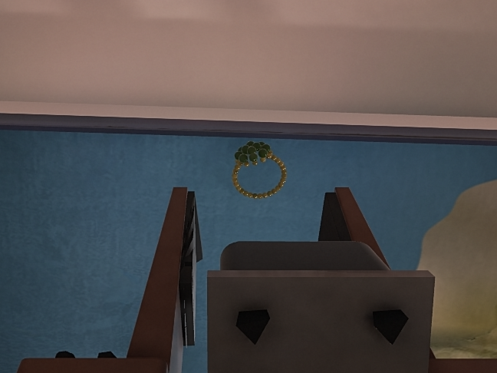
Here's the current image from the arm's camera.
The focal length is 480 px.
> Do you know how far the fingertips are from the gold bead ring located at x=265, y=150?
1.4 inches
> How far ahead of your fingertips is the spot at pixel x=327, y=43, counting only the way the gripper faces?
2.0 inches
> Are my fingertips within 1.3 inches of the spot at pixel x=244, y=84? Return a boolean.
false
> To grab the spot at pixel x=327, y=43, do I steer left or right?
right
